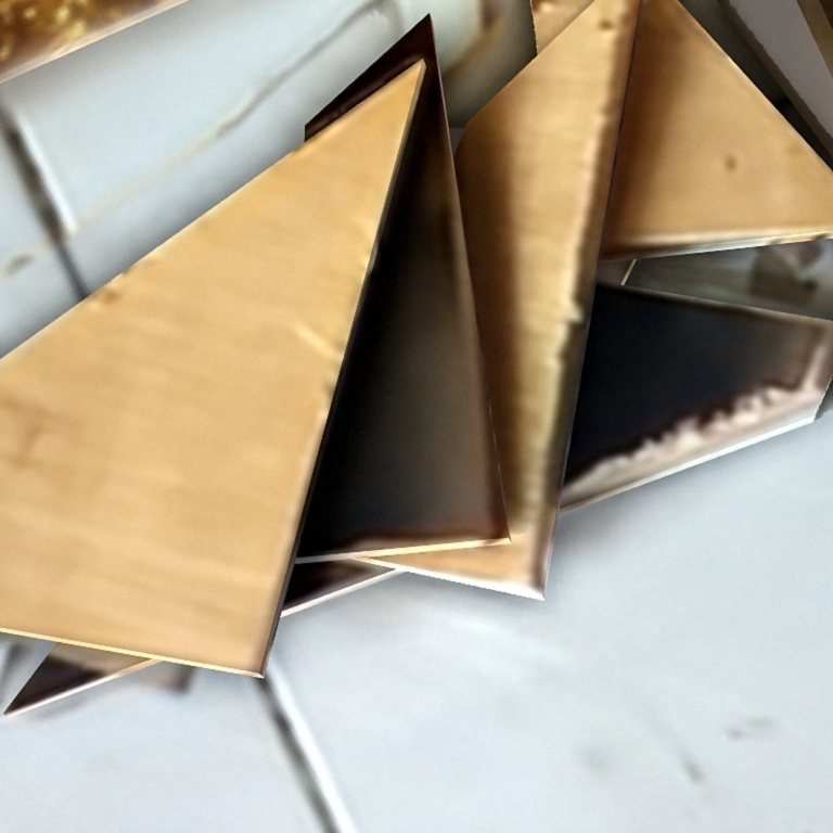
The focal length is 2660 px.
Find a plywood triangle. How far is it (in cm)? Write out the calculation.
Location: (187, 523)
Edges: (71, 308), (342, 380)
Apparent span = sqrt((342 - 71)^2 + (380 - 308)^2) = 280 px
Physical span ≈ 5.8 cm
Depth = focal length * physical span / apparent span = 2660 * 5.8 / 280 = 55.1 cm
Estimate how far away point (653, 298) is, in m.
0.531
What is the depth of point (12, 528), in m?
0.518
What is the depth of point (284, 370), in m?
0.519
